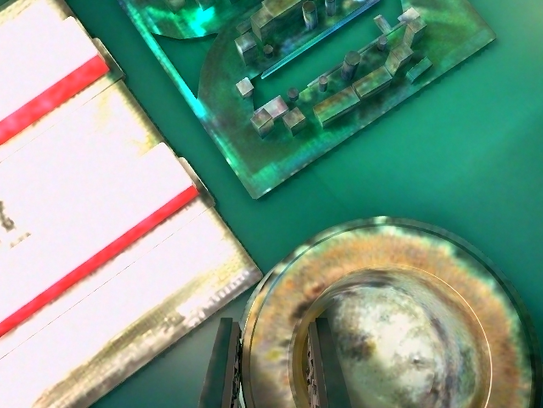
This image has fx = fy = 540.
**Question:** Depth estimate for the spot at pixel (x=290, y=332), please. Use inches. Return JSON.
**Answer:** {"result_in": 7}

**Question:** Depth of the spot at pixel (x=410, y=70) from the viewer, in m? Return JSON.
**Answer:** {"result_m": 0.28}

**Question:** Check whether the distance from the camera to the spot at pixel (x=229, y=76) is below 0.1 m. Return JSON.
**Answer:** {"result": false}

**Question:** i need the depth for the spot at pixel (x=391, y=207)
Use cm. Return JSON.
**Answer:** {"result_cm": 27}

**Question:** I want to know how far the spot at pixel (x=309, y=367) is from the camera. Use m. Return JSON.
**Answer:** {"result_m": 0.18}

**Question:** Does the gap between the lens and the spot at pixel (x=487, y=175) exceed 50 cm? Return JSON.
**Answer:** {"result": false}

